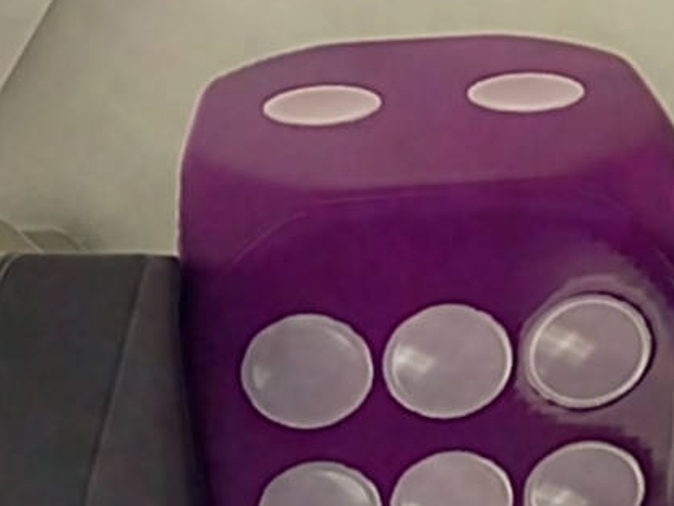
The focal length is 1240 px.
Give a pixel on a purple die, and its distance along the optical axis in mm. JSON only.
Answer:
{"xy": [433, 432], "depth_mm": 86}

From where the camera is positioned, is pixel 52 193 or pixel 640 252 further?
pixel 52 193

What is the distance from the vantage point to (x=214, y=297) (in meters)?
0.081

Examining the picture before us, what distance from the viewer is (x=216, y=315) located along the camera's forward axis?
0.082 meters

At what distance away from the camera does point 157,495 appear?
78mm

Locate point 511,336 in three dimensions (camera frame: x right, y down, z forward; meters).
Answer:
(0.012, 0.006, 0.082)

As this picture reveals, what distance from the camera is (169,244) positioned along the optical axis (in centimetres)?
23.1

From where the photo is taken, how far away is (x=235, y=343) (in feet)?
0.271

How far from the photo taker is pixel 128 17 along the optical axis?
24.1 cm

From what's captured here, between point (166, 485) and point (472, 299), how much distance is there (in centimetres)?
2.3

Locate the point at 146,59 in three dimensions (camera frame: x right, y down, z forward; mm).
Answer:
(-36, -36, 237)

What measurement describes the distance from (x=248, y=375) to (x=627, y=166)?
0.094 ft

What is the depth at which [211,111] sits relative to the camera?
9.4 cm

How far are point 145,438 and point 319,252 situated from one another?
1.6cm

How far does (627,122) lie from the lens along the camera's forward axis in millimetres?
86

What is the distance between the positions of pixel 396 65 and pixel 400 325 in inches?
1.09
